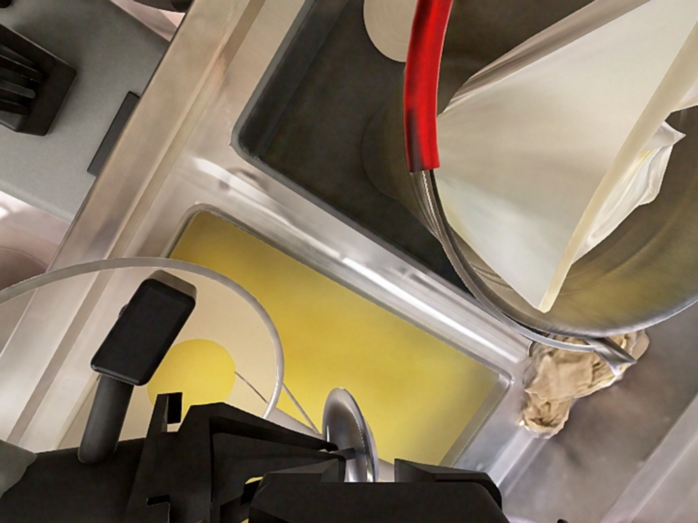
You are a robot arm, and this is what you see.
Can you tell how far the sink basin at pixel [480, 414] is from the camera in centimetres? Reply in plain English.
From the lens, the sink basin at pixel [480, 414] is about 42.9 centimeters away.
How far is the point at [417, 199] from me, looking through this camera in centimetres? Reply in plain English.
The estimated depth of the point at [417, 199] from the camera is 26.9 centimeters.
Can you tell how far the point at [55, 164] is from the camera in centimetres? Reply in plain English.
From where the picture was taken, the point at [55, 164] is about 72.5 centimeters away.
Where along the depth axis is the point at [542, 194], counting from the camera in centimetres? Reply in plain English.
Along the camera's viewing axis, the point at [542, 194] is 18.4 centimeters out.
